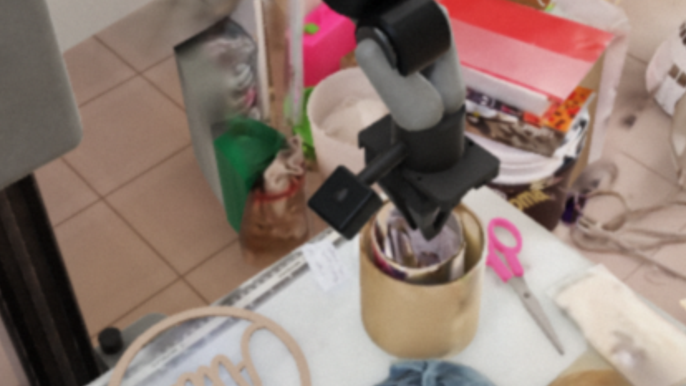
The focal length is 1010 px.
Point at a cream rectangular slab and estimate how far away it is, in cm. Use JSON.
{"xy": [642, 340], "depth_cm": 89.8}
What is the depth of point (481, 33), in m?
1.923
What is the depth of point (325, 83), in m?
2.038
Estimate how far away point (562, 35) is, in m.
1.914
